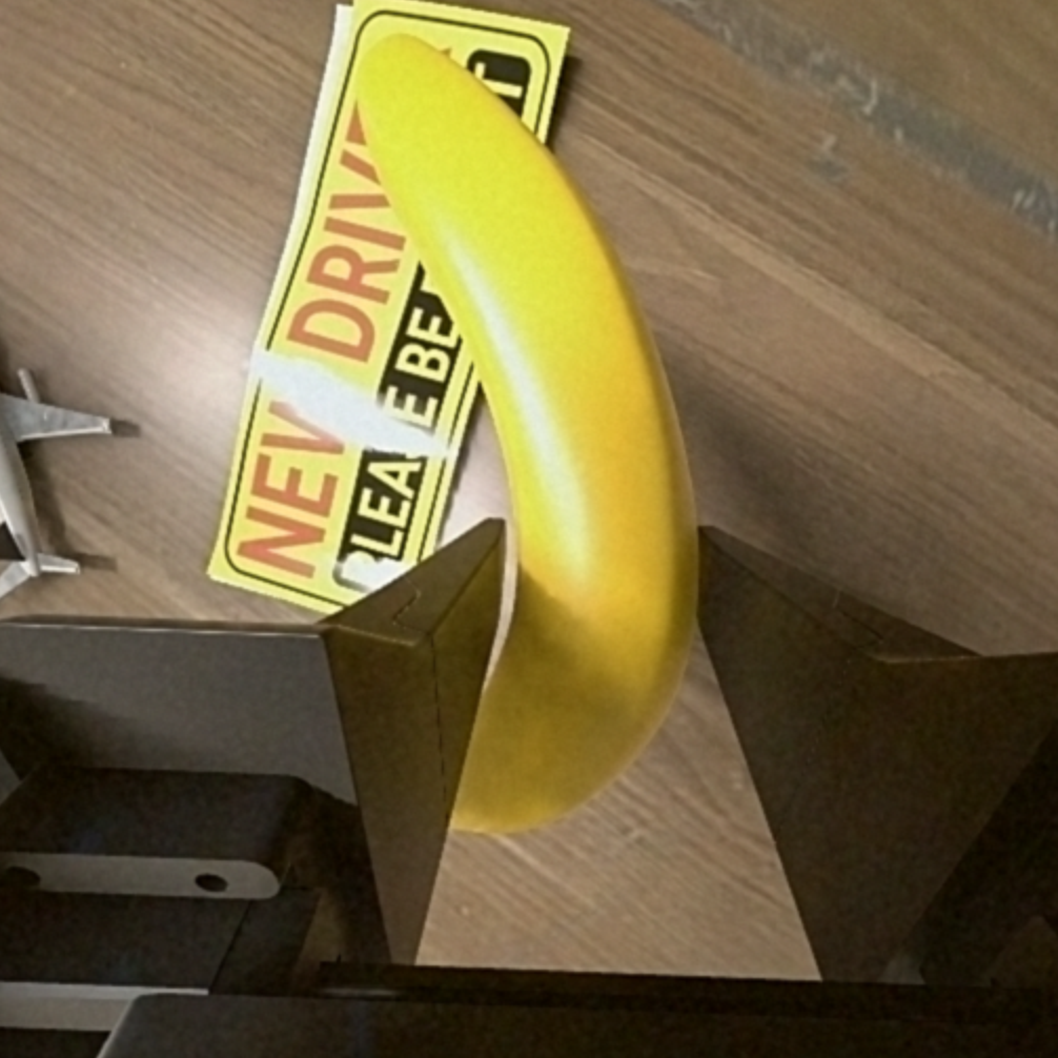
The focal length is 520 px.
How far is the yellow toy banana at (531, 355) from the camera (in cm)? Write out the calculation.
Real size ≈ 12.3 cm
Edges: (499, 97), (588, 800)
Size in pixels = sqrt((588 - 499)^2 + (800 - 97)^2) = 709 px
Distance from the camera = focal length * real size / size in pixels = 520 * 12.3 / 709 = 9.0 cm
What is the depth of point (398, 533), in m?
0.238
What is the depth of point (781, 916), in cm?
23.5
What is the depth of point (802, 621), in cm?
7.0
